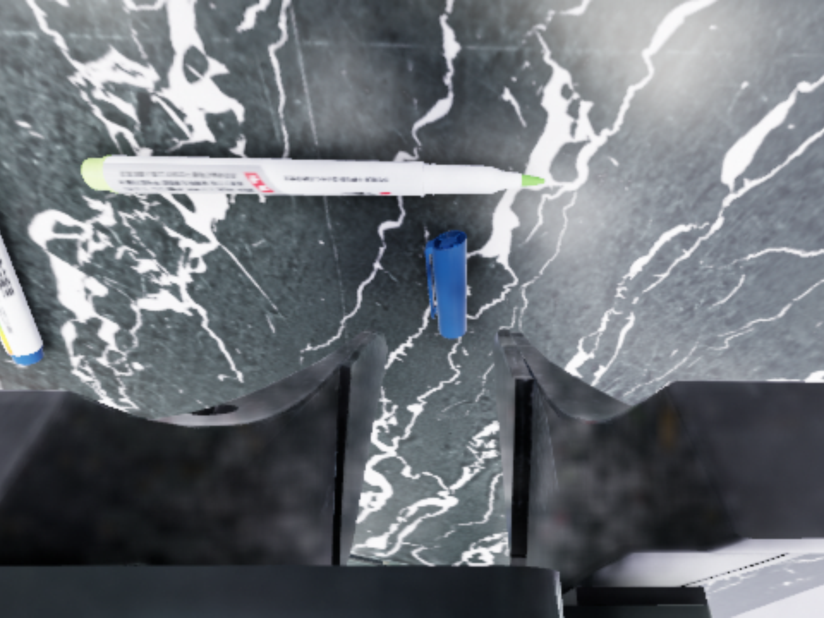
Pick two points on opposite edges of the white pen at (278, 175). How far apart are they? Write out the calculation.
Real span ≈ 13.5 cm
Endpoints: (82, 174), (545, 178)
Span in the image = √((545 − 82)² + (178 − 174)²) = 463 px
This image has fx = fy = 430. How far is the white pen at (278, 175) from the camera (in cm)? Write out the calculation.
Distance = focal length × real span ÷ span in the image = 430 × 13.5 ÷ 463 = 12.5 cm
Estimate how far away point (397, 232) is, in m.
0.148
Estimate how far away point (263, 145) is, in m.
0.129
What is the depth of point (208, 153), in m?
0.131
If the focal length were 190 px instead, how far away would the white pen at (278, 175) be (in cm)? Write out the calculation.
Distance = focal length × real span ÷ span in the image = 190 × 13.5 ÷ 463 = 5.5 cm
